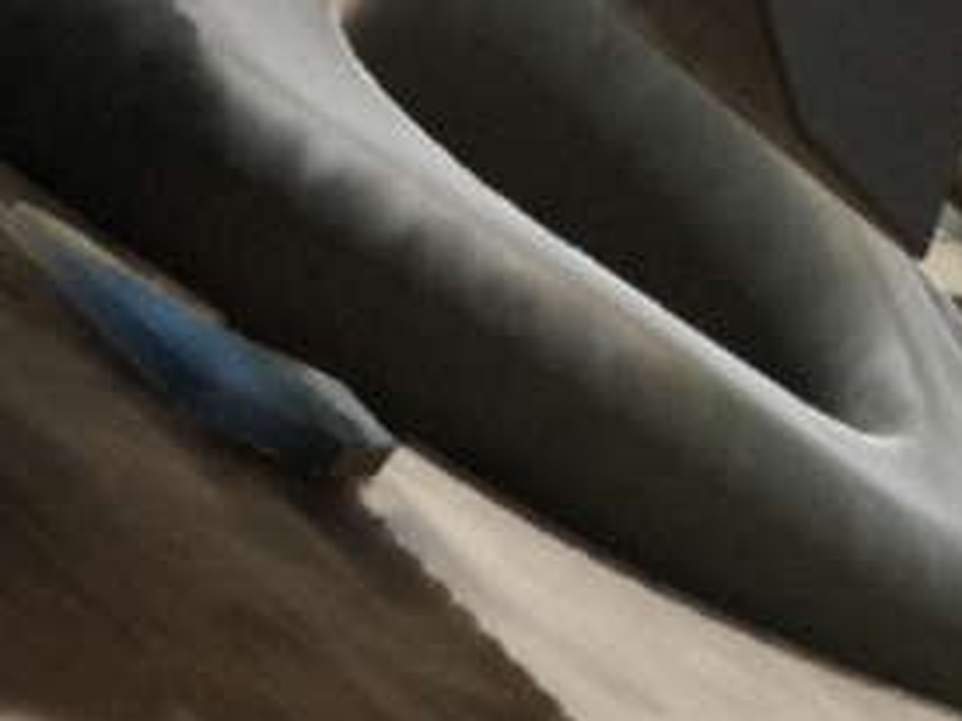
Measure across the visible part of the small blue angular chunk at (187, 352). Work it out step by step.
True span ≈ 5.3 cm
Edge pixels: (42, 269), (384, 467)
Span in pixels = √((384 − 42)² + (467 − 269)²) = 395 px
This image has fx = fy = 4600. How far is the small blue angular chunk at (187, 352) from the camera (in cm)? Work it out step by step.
Distance = focal length × true span ÷ span in pixels = 4600 × 5.3 ÷ 395 = 61.7 cm
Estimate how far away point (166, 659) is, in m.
0.484
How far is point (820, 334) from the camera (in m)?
0.781
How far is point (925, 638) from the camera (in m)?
0.723
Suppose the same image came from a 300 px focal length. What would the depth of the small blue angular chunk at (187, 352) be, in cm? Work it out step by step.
Distance = focal length × true span ÷ span in pixels = 300 × 5.3 ÷ 395 = 4.0 cm
